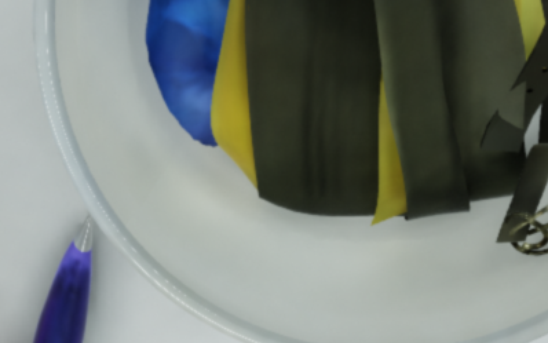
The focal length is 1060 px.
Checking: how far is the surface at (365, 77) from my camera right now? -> 7.7 in
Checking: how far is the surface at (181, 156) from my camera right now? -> 8.5 in
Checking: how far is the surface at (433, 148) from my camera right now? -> 7.7 in
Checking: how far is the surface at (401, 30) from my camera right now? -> 7.1 in
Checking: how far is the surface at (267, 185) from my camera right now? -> 8.1 in
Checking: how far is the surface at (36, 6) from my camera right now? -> 6.5 in
